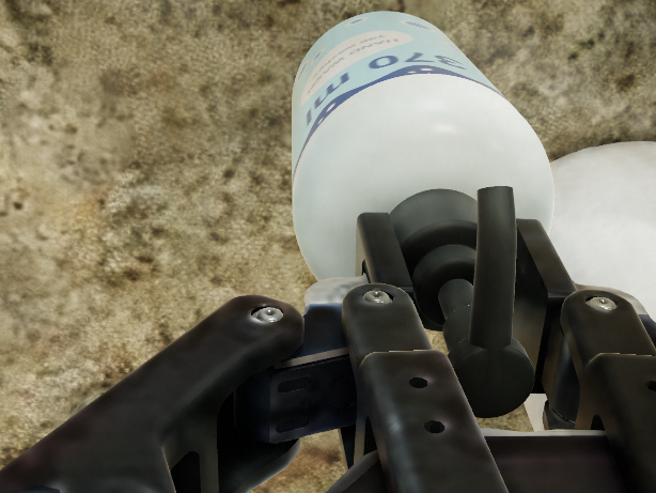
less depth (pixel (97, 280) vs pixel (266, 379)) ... pixel (266, 379)
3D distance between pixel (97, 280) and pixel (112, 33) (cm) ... 11.5
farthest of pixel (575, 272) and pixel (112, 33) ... pixel (112, 33)
